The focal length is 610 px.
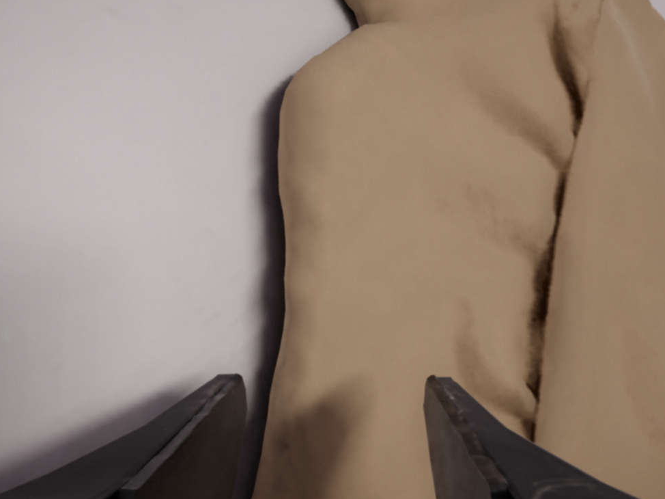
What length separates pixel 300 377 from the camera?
15.6cm

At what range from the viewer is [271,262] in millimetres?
178

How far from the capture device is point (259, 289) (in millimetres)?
174

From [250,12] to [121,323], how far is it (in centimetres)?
9.9

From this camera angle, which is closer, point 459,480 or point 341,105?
point 459,480

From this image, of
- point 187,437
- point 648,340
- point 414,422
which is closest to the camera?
point 187,437

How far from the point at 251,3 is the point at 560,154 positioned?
11.8 cm

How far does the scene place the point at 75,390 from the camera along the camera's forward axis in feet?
0.463

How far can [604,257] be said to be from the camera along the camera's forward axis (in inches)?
8.24

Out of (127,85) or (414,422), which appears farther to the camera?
(414,422)

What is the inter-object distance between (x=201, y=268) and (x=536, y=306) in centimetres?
11.4

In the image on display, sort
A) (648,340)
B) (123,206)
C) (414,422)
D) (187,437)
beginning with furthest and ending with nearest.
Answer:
1. (648,340)
2. (414,422)
3. (123,206)
4. (187,437)

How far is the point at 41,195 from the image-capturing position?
0.141 m

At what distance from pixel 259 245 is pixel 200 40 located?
6.0cm

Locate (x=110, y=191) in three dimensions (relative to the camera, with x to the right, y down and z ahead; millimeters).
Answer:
(-55, -15, 151)

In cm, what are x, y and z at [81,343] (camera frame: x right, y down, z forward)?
(-5.9, 2.2, 14.3)

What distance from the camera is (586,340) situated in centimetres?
20.0

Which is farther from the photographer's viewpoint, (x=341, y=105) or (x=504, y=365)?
(x=504, y=365)

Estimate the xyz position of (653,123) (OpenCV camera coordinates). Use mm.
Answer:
(129, -51, 243)

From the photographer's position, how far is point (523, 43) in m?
0.215

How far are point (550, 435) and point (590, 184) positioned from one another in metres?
0.087

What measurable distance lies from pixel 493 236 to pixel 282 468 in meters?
0.100

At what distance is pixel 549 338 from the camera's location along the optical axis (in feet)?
0.662
